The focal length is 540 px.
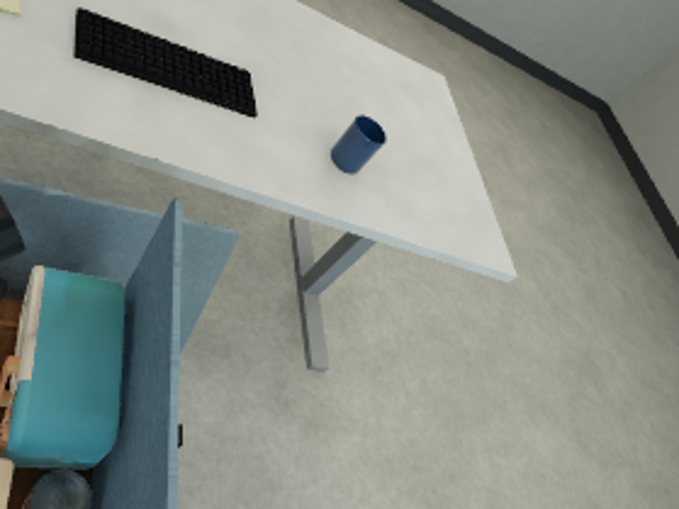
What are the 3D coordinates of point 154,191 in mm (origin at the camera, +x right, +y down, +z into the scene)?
(-656, -216, 1821)

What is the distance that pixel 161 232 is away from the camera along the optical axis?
0.576 m

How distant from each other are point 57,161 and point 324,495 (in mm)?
1343

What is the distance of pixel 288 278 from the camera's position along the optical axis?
1963 mm

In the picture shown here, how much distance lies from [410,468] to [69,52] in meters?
1.553

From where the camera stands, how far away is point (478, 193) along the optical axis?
1.504 m

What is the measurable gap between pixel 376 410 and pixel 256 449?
0.513 meters

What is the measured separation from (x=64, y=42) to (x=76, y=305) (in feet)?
1.939

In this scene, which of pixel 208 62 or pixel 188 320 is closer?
pixel 188 320

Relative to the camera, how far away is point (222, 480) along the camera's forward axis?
1365mm

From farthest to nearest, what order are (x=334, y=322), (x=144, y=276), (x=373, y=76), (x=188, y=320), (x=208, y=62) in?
(x=334, y=322) → (x=373, y=76) → (x=208, y=62) → (x=188, y=320) → (x=144, y=276)

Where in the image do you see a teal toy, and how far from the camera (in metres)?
(74,361), 0.522 metres

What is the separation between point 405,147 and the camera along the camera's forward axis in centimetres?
141.9

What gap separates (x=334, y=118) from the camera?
1304 mm

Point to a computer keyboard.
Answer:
(127, 57)

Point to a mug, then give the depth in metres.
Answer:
(349, 152), 1.161 metres

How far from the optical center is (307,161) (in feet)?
3.755

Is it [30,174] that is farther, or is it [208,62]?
[30,174]

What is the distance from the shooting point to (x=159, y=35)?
3.592 ft

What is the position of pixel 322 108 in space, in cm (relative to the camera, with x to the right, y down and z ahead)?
(-5.6, -32.6, 129.8)
